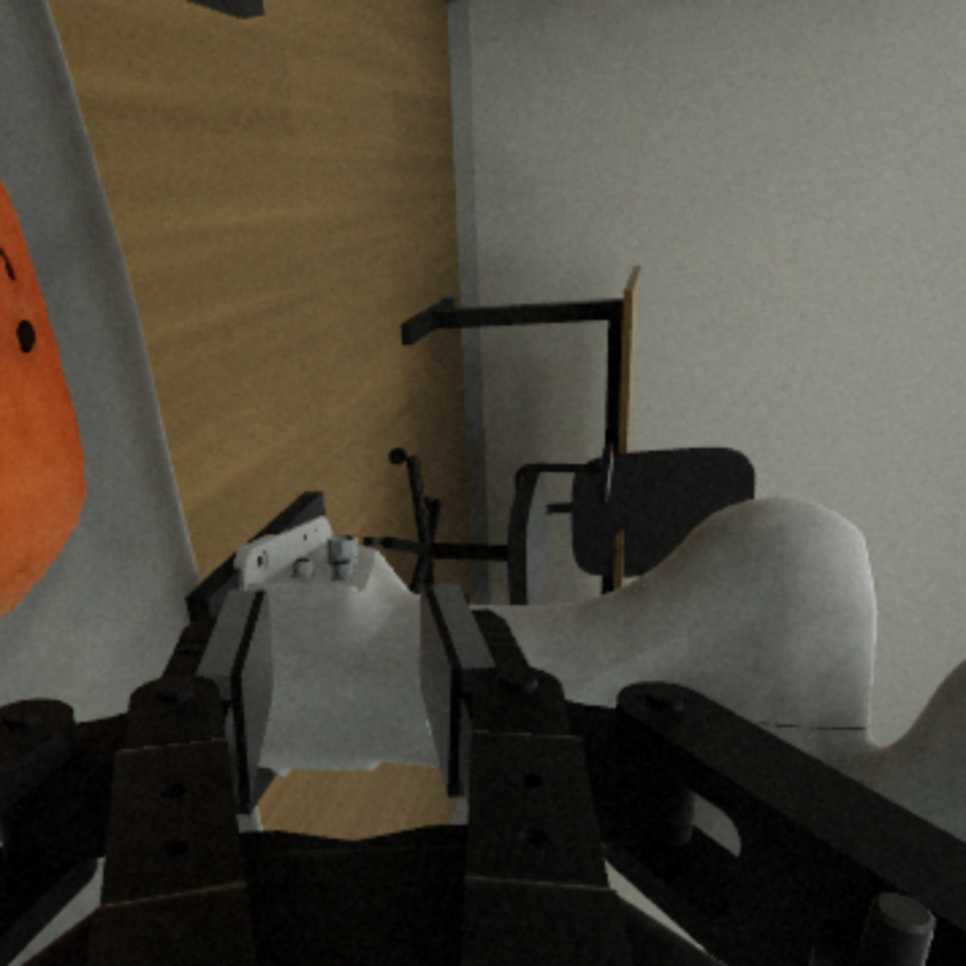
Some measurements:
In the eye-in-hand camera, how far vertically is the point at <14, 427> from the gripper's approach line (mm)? up 19
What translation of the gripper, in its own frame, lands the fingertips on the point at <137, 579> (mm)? left 114 / down 102 / forward 309
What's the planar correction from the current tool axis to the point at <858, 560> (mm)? right 286 / down 88
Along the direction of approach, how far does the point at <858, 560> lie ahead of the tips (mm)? 289
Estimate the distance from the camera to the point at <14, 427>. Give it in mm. 255
